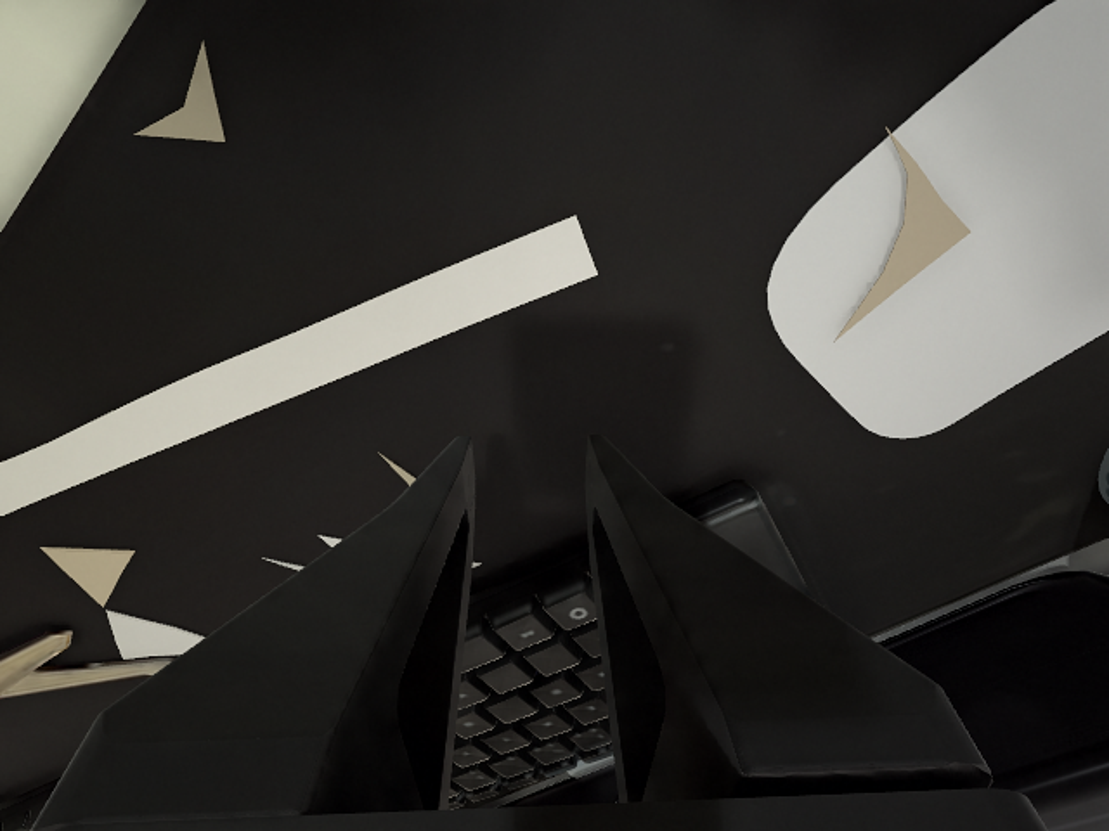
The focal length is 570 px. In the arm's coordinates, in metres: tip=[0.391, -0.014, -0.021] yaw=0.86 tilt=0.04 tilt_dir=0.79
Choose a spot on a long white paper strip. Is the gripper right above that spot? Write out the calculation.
Long white paper strip: at (477, 293)
Going straight down, the gripper lands at: (525, 378)
Error right in the image: about -0.010 m
Error up in the image: about 0.023 m
Image right, in the arm's axes = (cos(yaw), sin(yaw)) = (cos(0.86), sin(0.86)) = (0.652, 0.758)
Image up, in the arm's axes = (-sin(yaw), cos(yaw)) = (-0.758, 0.652)
Move = error right * image right + error up * image up = -0.010 * (0.652, 0.758) + 0.023 * (-0.758, 0.652) = (-0.024, 0.007) m
New position = tip + move = (0.391, -0.014) + (-0.024, 0.007) = (0.367, -0.007) m
Distance to move = sqrt((-0.024)^2 + 0.007^2) = 0.025 m
Lined up (within 0.02 m)? 0.025 >= 0.02, so no
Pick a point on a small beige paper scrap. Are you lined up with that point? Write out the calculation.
Small beige paper scrap: at (188, 123)
Going straight down, the gripper lands at: (525, 378)
Error right in the image: about -0.060 m
Error up in the image: about 0.057 m
Image right, in the arm's axes = (cos(yaw), sin(yaw)) = (cos(0.86), sin(0.86)) = (0.652, 0.758)
Image up, in the arm's axes = (-sin(yaw), cos(yaw)) = (-0.758, 0.652)
Move = error right * image right + error up * image up = -0.060 * (0.652, 0.758) + 0.057 * (-0.758, 0.652) = (-0.082, -0.008) m
New position = tip + move = (0.391, -0.014) + (-0.082, -0.008) = (0.309, -0.022) m
Distance to move = sqrt((-0.082)^2 + (-0.008)^2) = 0.082 m
Lined up (within 0.02 m)? 0.082 >= 0.02, so no
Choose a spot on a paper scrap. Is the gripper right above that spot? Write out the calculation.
Paper scrap: at (127, 627)
Going straight down, the gripper lands at: (525, 378)
Error right in the image: about -0.132 m
Error up in the image: about -0.092 m
Image right, in the arm's axes = (cos(yaw), sin(yaw)) = (cos(0.86), sin(0.86)) = (0.652, 0.758)
Image up, in the arm's axes = (-sin(yaw), cos(yaw)) = (-0.758, 0.652)
Move = error right * image right + error up * image up = -0.132 * (0.652, 0.758) + (-0.092) * (-0.758, 0.652) = (-0.016, -0.160) m
New position = tip + move = (0.391, -0.014) + (-0.016, -0.160) = (0.375, -0.174) m
Distance to move = sqrt((-0.016)^2 + (-0.160)^2) = 0.161 m
Lined up (within 0.02 m)? 0.161 >= 0.02, so no
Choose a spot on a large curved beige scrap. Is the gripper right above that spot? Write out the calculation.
Large curved beige scrap: at (922, 238)
Going straight down, the gripper lands at: (525, 378)
Error right in the image: about 0.086 m
Error up in the image: about 0.035 m
Image right, in the arm's axes = (cos(yaw), sin(yaw)) = (cos(0.86), sin(0.86)) = (0.652, 0.758)
Image up, in the arm's axes = (-sin(yaw), cos(yaw)) = (-0.758, 0.652)
Move = error right * image right + error up * image up = 0.086 * (0.652, 0.758) + 0.035 * (-0.758, 0.652) = (0.030, 0.088) m
New position = tip + move = (0.391, -0.014) + (0.030, 0.088) = (0.421, 0.074) m
Distance to move = sqrt(0.030^2 + 0.088^2) = 0.093 m
Lined up (within 0.02 m)? 0.093 >= 0.02, so no
